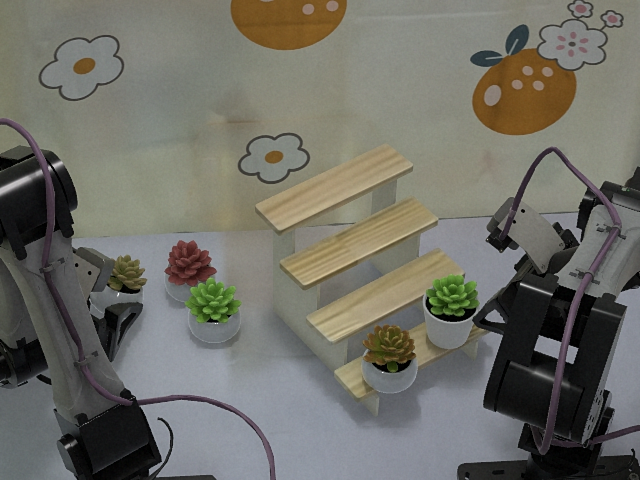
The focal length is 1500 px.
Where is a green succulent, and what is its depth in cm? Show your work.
Location: (454, 302)
Edge pixels: (451, 274), (451, 349)
Size in the image = 349 - 274 = 75 px
True size ~ 8.9 cm
Distance = focal length * true size / size in the image = 1500 * 8.9 / 75 = 178.0 cm
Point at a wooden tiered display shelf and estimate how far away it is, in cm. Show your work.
Location: (298, 301)
Edge pixels: (287, 324), (441, 249)
Size in the image = sqrt((441 - 287)**2 + (324 - 249)**2) = 171 px
True size ~ 20.9 cm
Distance = focal length * true size / size in the image = 1500 * 20.9 / 171 = 183.3 cm
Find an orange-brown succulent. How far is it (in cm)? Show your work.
Location: (394, 360)
Edge pixels: (389, 326), (389, 393)
Size in the image = 393 - 326 = 67 px
True size ~ 7.8 cm
Distance = focal length * true size / size in the image = 1500 * 7.8 / 67 = 174.6 cm
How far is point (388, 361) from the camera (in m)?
1.67
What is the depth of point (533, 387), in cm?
127.7
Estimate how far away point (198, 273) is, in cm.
184.1
